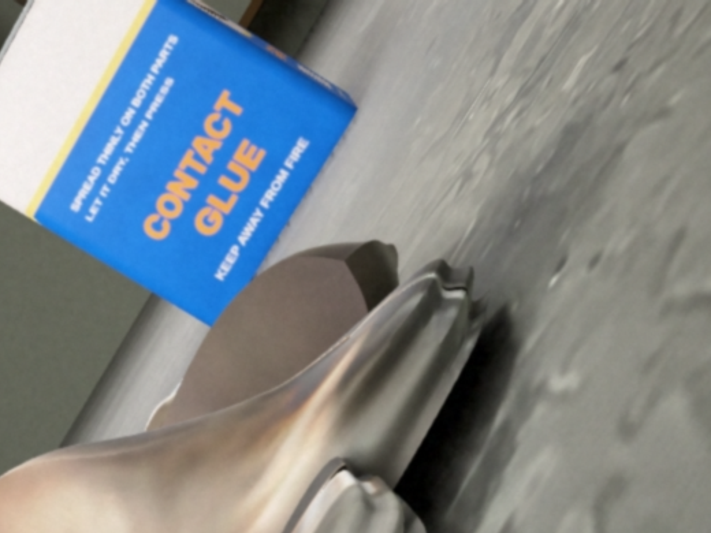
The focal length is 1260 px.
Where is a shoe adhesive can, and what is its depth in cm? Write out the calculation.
Location: (112, 107)
Opposite edges: (4, 43), (290, 214)
Size in pixels = √((290 − 4)² + (214 − 43)²) = 333 px
Actual size ≈ 26.7 cm
Distance = focal length × actual size ÷ size in pixels = 1260 × 26.7 ÷ 333 = 101.0 cm
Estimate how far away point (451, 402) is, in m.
0.337
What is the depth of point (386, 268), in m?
0.401
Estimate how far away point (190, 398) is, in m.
0.418
